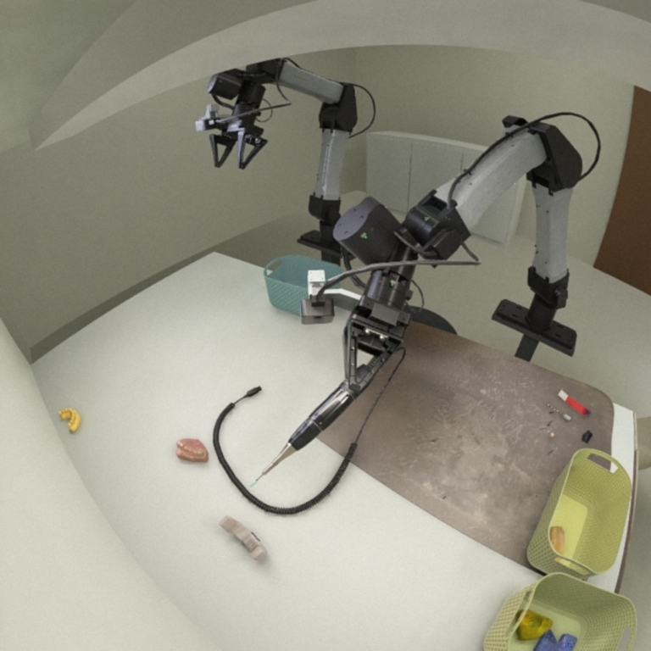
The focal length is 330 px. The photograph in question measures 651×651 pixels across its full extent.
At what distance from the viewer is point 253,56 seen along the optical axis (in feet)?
0.436

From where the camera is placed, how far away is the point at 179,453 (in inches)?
16.91

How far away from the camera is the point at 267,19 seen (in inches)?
2.75

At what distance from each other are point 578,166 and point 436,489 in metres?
0.527

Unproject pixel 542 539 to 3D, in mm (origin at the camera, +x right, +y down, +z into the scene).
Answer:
(244, 241, 256)

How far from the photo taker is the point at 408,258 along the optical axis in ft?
1.376

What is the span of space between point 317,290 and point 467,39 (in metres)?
0.335

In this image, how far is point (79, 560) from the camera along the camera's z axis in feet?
0.561

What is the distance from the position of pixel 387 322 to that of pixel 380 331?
1.7 cm

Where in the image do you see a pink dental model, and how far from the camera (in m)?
(194, 445), 0.443 m

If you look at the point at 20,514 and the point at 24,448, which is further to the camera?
the point at 24,448

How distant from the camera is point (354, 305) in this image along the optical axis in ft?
1.385

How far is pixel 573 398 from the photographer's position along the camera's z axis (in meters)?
0.484

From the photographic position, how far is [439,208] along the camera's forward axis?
16.83 inches

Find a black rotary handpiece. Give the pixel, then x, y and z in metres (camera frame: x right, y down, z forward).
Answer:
[305,433], at (-0.023, 0.125, 0.364)

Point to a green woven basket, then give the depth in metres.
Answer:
[582, 498], 0.332 metres

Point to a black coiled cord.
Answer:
(234,480)

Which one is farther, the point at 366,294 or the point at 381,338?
the point at 366,294

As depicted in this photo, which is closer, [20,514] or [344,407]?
[20,514]

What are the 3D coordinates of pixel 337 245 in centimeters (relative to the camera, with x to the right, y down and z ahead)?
(3.6, -23.3, 93.2)

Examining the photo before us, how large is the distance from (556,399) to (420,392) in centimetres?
26.9
